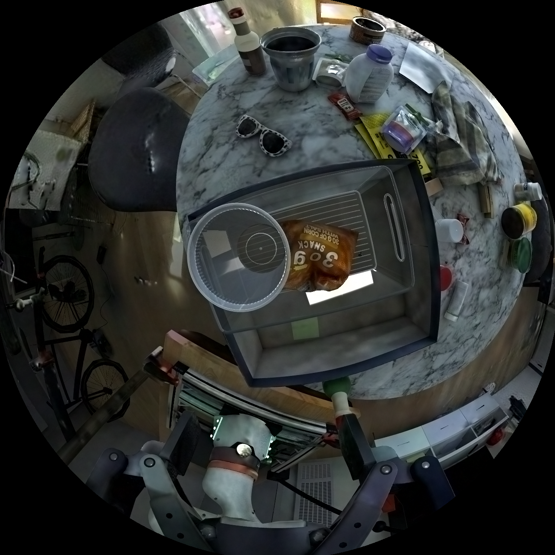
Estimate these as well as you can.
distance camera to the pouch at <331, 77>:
8.8 inches.
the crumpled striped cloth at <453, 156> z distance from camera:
7.7 inches.
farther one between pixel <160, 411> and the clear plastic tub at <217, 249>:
Pixel <160, 411>.
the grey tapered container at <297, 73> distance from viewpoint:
7.8 inches.
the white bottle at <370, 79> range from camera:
6.6 inches.
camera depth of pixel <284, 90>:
10.2 inches.
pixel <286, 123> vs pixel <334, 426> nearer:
Pixel <286, 123>.
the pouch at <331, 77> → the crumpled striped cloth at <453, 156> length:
10.7 inches.
